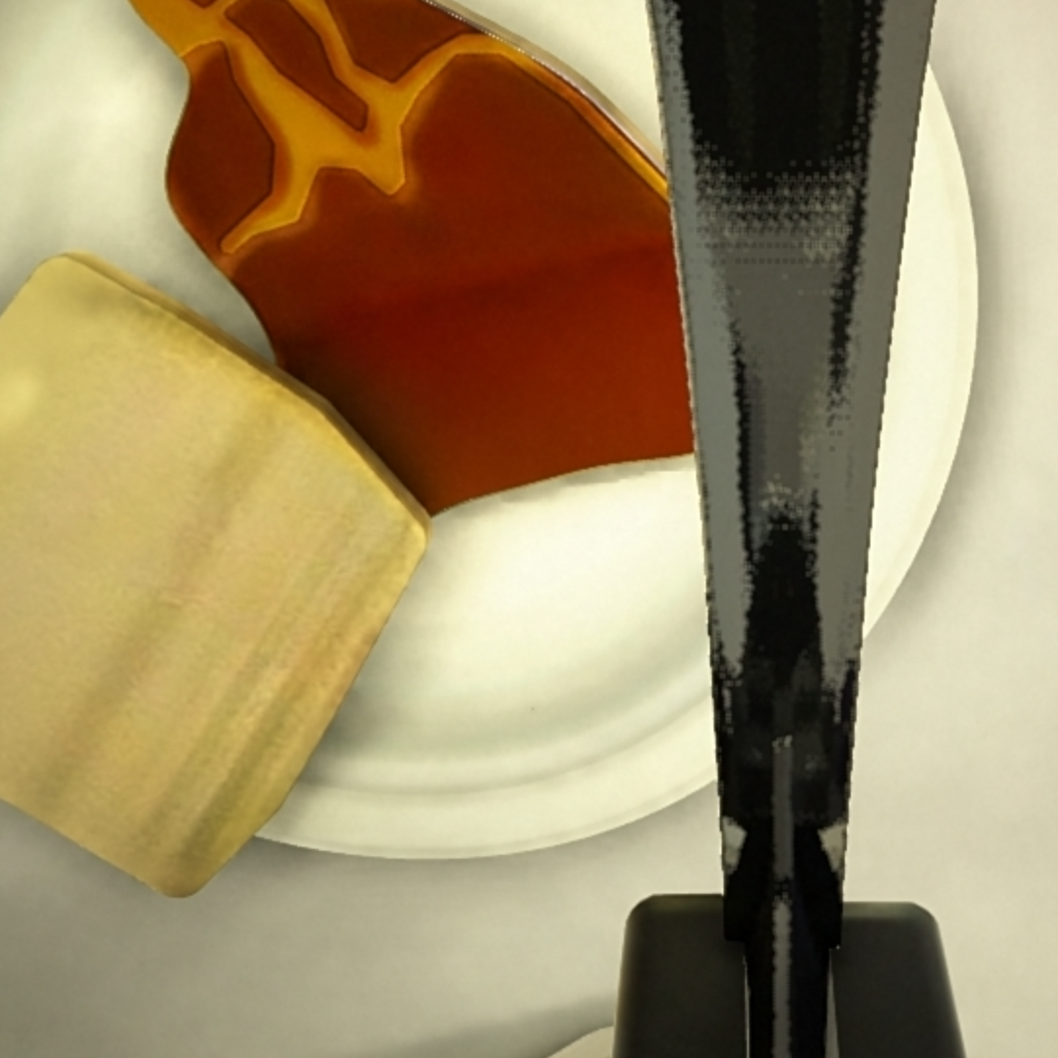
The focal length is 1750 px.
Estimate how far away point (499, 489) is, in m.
0.233
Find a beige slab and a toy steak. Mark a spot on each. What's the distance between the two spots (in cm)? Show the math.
Beige slab: pixel (220, 620), depth ≈ 22.9 cm
Toy steak: pixel (454, 257), depth ≈ 22.2 cm
Offset in the image plane ≈ 5.6 cm
Depth offset = 22.9 - 22.2 = 0.7 cm
Total distance = √(offset in the image plane² + depth offset²) = √(5.6² + 0.7²) = 5.6 cm
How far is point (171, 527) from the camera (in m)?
0.225
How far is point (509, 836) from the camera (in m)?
0.246
